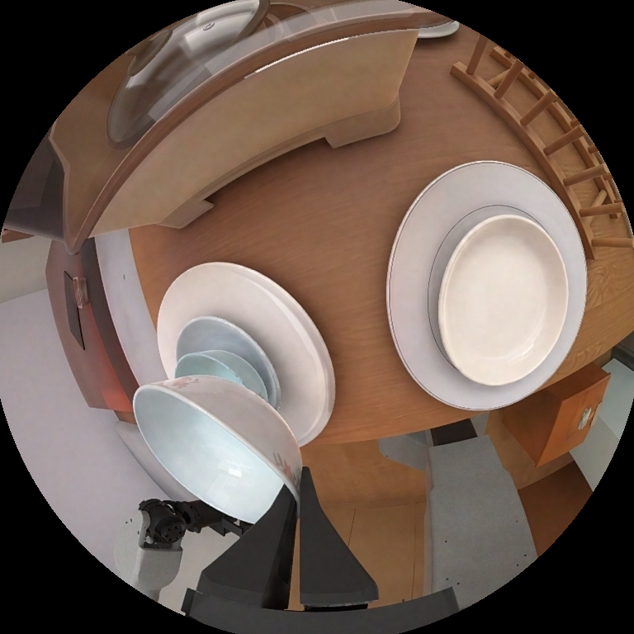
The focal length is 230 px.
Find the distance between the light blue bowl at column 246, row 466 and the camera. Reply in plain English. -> The light blue bowl at column 246, row 466 is at a depth of 141 millimeters.
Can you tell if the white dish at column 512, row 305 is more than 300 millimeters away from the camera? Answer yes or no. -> no
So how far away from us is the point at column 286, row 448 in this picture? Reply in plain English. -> The point at column 286, row 448 appears at a camera distance of 91 millimeters.
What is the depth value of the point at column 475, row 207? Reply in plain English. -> Looking through the camera, the point at column 475, row 207 is about 148 millimeters away.
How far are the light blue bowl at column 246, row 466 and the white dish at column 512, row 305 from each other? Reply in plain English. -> Straight-line distance, the light blue bowl at column 246, row 466 to the white dish at column 512, row 305: 269 millimeters.
